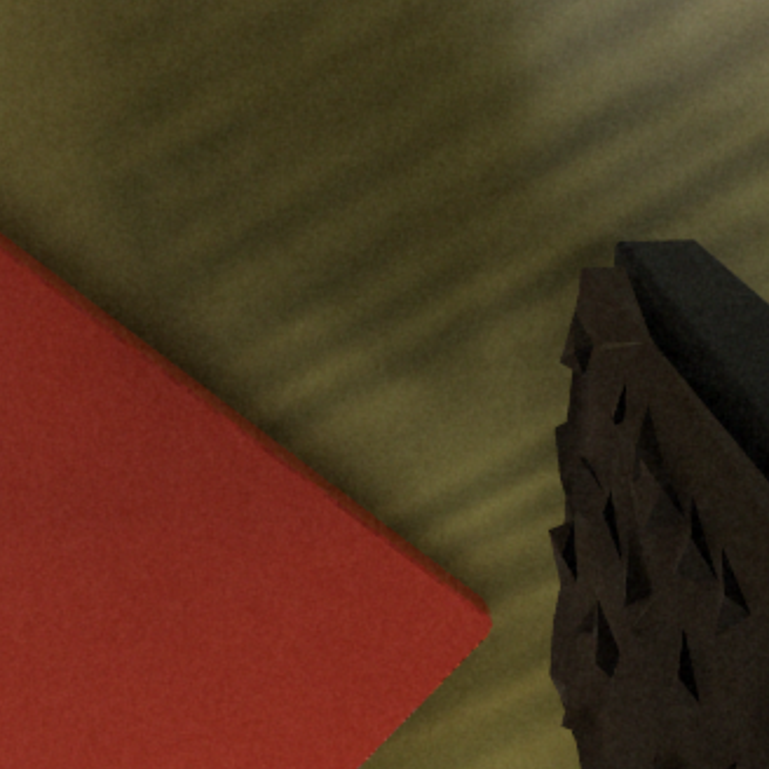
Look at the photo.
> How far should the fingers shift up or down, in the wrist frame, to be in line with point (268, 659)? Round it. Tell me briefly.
Should be 3 centimeters down.
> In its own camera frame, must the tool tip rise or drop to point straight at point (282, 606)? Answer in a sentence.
Nudge it down.
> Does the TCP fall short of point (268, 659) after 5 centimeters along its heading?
no
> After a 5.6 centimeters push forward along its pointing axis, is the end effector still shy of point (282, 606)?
no
